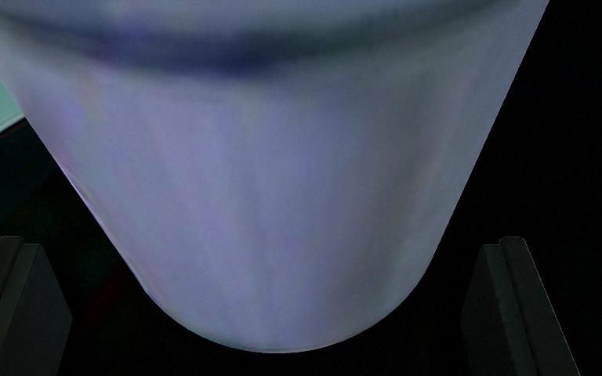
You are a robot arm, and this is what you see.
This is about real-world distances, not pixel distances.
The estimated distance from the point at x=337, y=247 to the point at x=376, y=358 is 1.9in.
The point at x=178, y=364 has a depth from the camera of 5.0in.
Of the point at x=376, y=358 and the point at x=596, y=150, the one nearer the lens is the point at x=376, y=358.
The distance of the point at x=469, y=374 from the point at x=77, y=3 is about 4.2in.
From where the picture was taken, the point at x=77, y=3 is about 1.7in away.
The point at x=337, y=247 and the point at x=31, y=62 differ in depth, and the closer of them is the point at x=31, y=62.
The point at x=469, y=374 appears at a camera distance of 4.9in.
